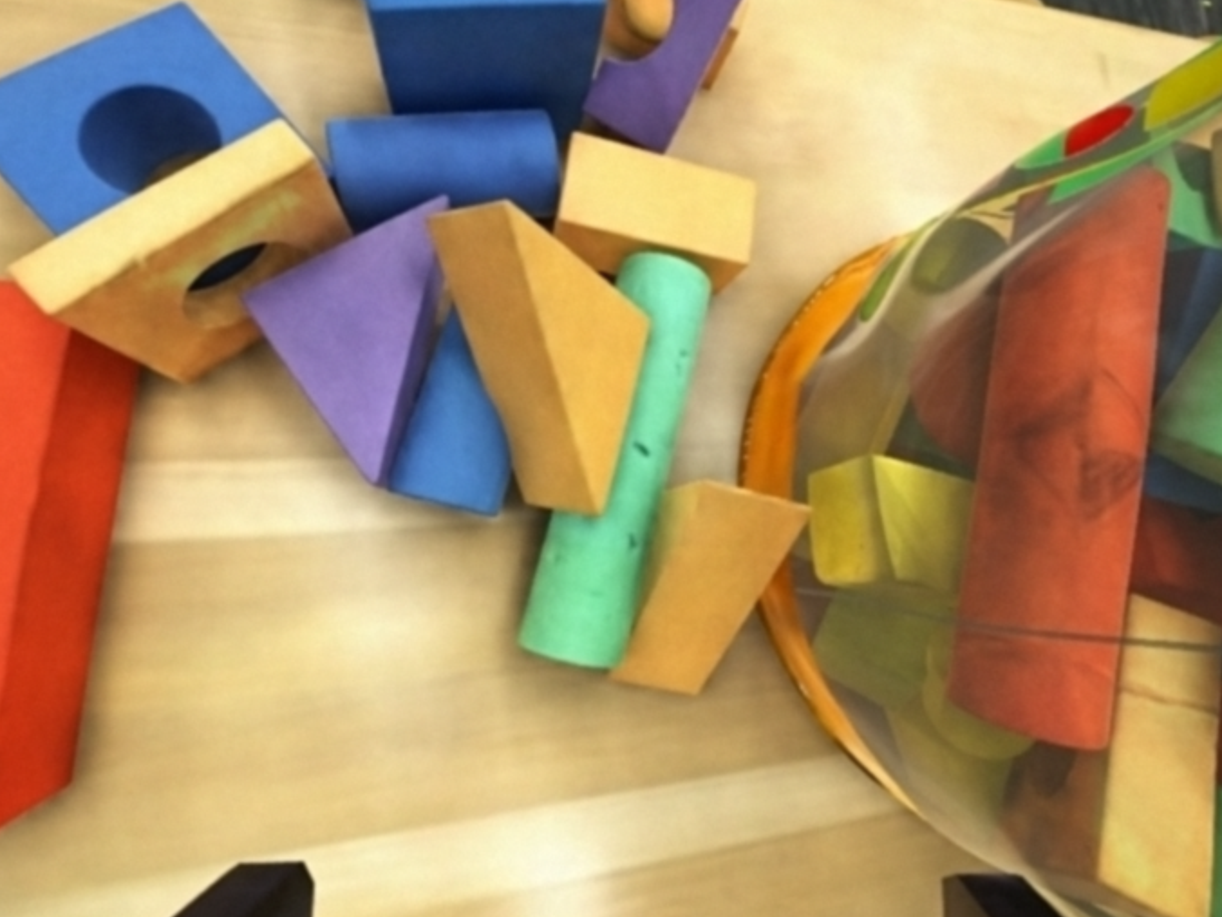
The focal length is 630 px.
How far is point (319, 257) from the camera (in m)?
0.205
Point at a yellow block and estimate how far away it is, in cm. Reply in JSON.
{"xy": [841, 529], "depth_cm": 20.6}
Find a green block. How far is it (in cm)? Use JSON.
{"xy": [573, 619], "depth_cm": 20.9}
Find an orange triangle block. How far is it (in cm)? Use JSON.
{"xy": [559, 321], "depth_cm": 19.0}
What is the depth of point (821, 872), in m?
0.256
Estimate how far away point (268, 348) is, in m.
0.232
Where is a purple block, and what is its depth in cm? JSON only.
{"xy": [387, 279], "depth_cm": 21.0}
